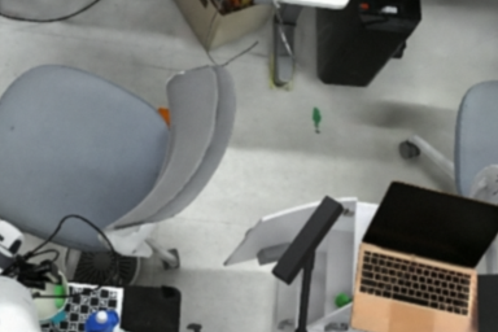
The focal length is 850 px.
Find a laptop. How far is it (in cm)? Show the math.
Pixel: (419, 252)
Edge pixels: (359, 250), (477, 278)
Span in the image = √((477 − 359)² + (278 − 250)²) = 121 px
Physical span ≈ 30.6 cm
Distance from the camera = focal length × physical span ÷ span in the image = 850 × 30.6 ÷ 121 = 215.0 cm
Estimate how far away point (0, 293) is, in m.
1.237
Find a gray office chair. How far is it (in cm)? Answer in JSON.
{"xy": [118, 165], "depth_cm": 233.8}
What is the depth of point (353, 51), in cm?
288.4
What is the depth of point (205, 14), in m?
2.942
